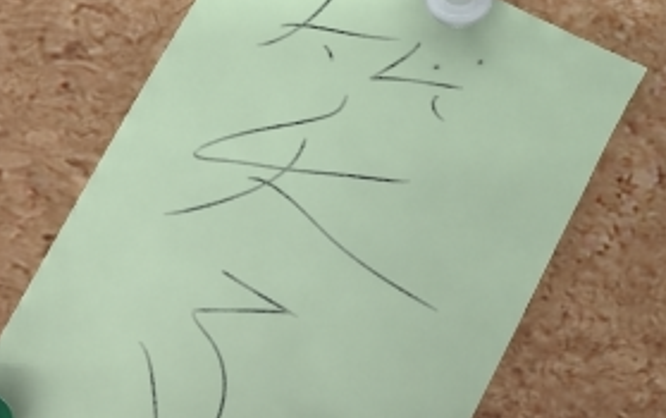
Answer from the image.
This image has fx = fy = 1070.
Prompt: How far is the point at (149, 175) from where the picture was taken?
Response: 12.3 cm.

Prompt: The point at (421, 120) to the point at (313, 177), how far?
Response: 1.5 cm.

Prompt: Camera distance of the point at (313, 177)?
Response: 12.5 cm.

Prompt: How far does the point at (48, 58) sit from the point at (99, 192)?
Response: 1.8 cm.

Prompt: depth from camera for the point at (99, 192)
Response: 12.3 cm.

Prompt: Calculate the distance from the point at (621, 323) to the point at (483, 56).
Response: 3.5 cm.

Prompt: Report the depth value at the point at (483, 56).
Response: 13.0 cm.

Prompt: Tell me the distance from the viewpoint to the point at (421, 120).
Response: 12.8 cm.

